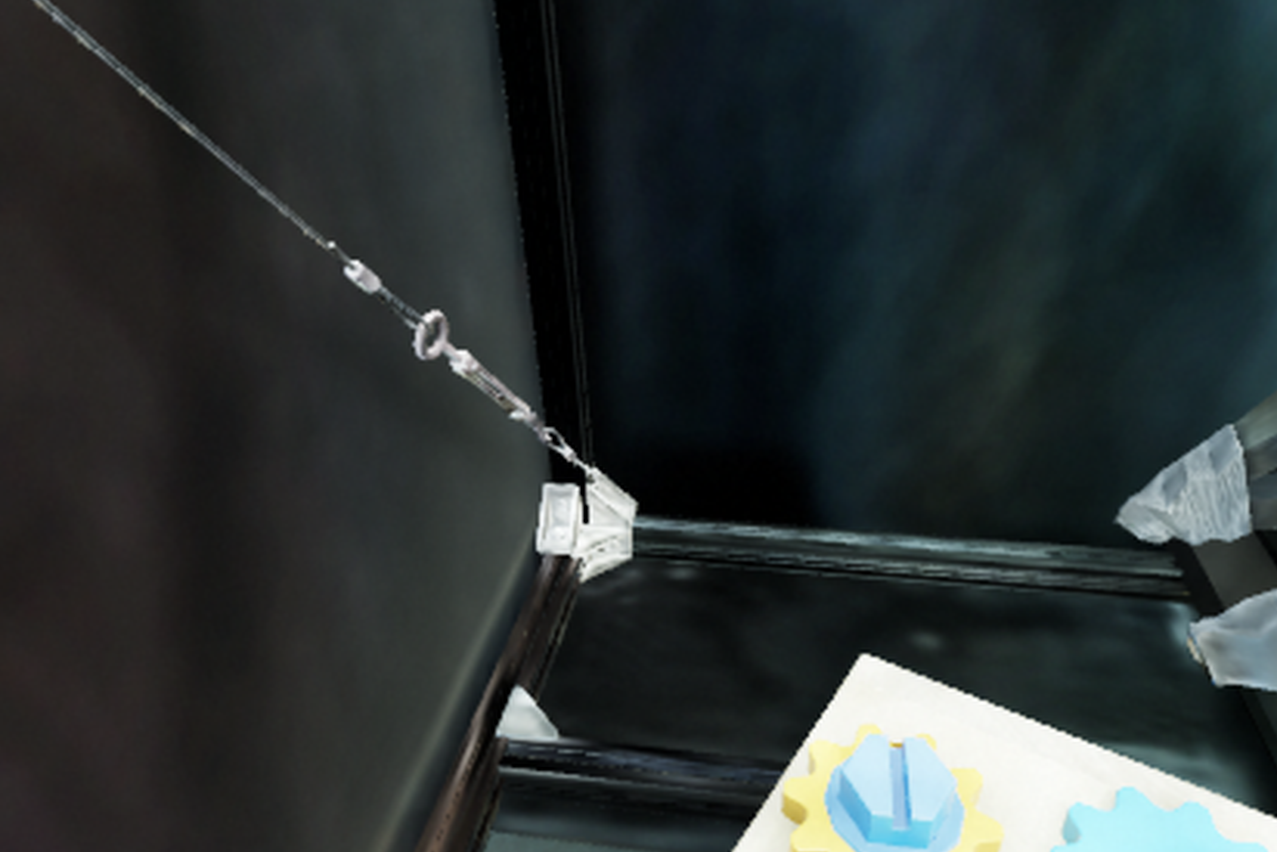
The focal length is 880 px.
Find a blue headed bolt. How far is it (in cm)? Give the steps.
Position in the image: (881, 825)
Edges: (852, 850), (941, 760)
Span in pixels = sqrt((941 - 852)^2 + (850 - 760)^2) = 127 px
Real span: about 3.0 cm
Distance = focal length * real span / span in pixels = 880 * 3.0 / 127 = 20.8 cm
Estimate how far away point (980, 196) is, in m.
0.403
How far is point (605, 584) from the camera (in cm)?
50.5
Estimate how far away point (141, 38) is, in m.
0.188
